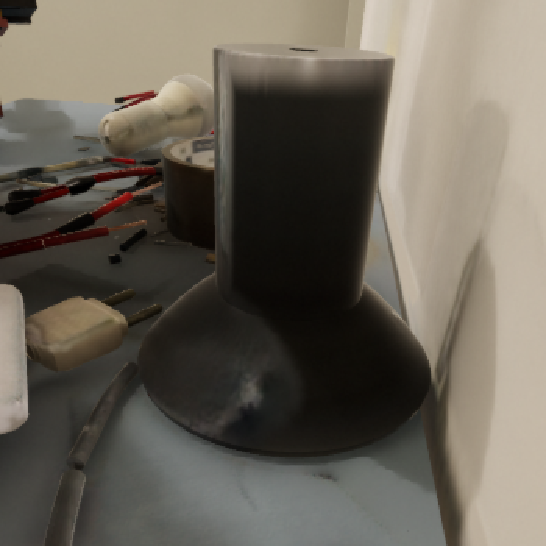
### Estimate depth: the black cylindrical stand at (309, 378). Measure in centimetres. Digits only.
15.9

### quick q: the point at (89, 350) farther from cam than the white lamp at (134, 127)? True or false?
False

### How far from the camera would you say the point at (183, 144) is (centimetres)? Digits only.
33.3

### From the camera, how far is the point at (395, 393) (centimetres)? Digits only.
16.9

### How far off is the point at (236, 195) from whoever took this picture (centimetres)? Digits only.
15.8

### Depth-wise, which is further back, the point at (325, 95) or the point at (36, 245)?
point at (36, 245)

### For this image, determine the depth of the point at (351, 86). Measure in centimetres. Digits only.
14.1

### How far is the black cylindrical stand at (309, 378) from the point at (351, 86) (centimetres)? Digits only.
8.3

